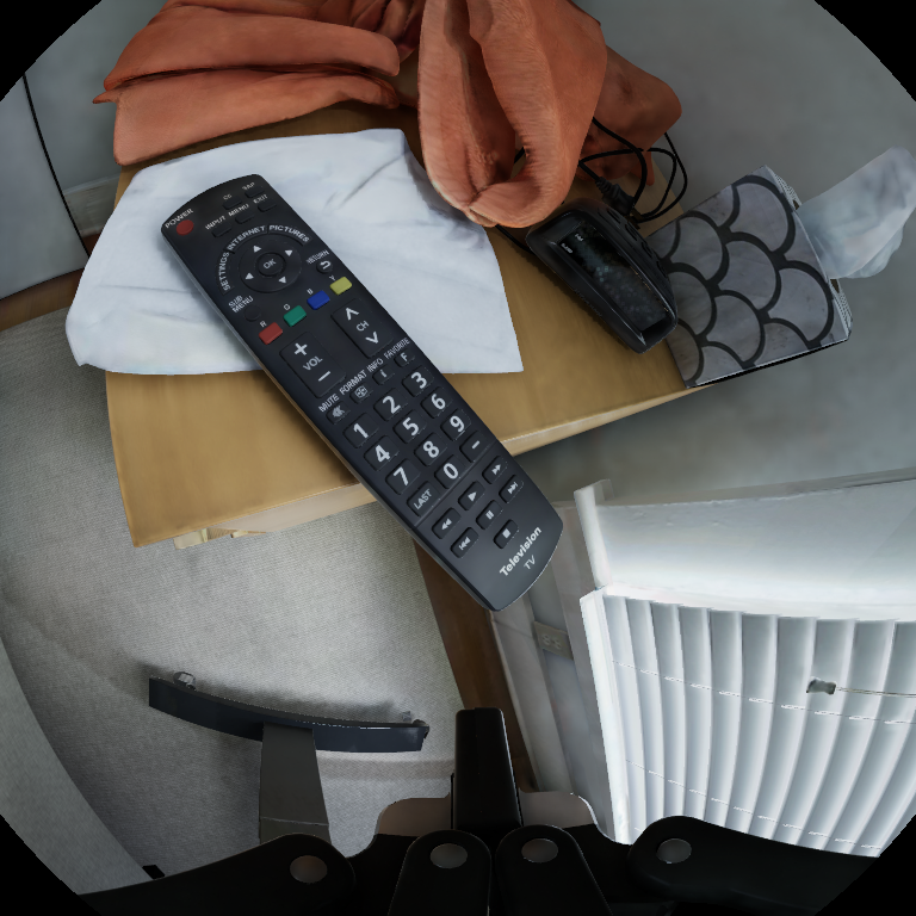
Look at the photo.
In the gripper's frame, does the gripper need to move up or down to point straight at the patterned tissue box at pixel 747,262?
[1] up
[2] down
1
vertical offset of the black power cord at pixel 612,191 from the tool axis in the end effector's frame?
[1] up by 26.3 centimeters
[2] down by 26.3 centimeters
1
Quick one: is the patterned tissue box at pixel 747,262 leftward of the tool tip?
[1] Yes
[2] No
2
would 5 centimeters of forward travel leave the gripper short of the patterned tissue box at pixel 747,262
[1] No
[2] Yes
2
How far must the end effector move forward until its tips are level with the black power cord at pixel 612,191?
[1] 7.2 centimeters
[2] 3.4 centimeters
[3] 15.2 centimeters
3
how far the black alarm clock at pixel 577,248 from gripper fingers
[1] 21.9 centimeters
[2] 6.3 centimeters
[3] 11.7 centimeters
1
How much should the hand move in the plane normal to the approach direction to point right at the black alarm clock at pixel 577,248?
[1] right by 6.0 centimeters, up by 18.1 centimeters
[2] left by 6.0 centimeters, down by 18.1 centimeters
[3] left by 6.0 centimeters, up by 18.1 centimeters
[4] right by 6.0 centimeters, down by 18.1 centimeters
1
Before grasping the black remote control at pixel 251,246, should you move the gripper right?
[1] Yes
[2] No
2
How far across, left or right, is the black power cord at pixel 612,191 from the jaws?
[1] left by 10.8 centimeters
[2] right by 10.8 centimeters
2
